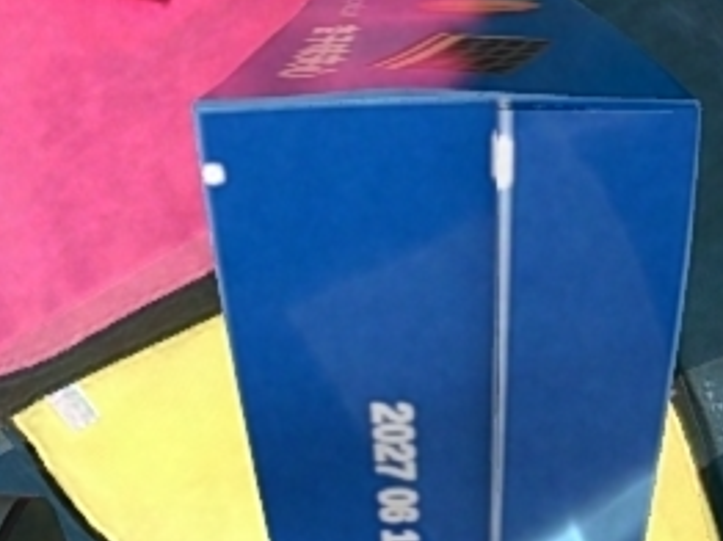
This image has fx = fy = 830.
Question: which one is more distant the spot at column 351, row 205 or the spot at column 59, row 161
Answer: spot at column 59, row 161

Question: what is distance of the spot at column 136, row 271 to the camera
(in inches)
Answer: 13.2

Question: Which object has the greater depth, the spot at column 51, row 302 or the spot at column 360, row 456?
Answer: spot at column 51, row 302

